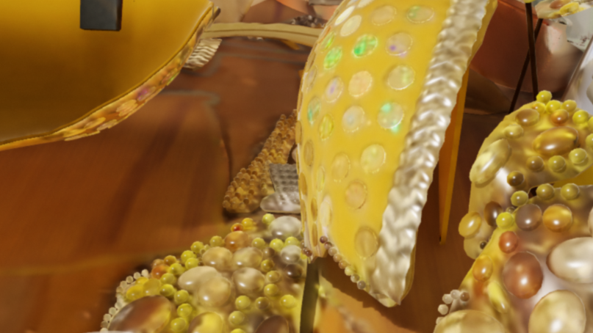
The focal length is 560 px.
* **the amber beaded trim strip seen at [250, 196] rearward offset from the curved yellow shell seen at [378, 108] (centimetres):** 11
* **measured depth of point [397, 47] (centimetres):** 21
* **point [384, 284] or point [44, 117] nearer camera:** point [384, 284]
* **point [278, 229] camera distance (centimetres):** 29
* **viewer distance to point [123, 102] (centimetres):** 26
